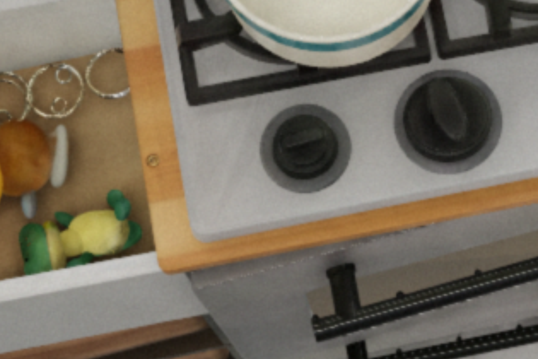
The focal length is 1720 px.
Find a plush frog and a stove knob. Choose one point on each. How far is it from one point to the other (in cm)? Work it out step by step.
Plush frog: pixel (87, 226), depth ≈ 99.7 cm
Stove knob: pixel (429, 113), depth ≈ 93.4 cm
Difference in the image plane ≈ 21.0 cm
Depth difference = 99.7 - 93.4 = 6.3 cm
Straight-line distance = √(difference in the image plane² + depth difference²) = √(21.0² + 6.3²) = 21.9 cm
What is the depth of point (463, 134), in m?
0.922
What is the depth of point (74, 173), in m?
1.038
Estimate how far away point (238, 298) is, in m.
1.006
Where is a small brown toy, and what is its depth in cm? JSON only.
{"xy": [43, 153], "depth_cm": 101.0}
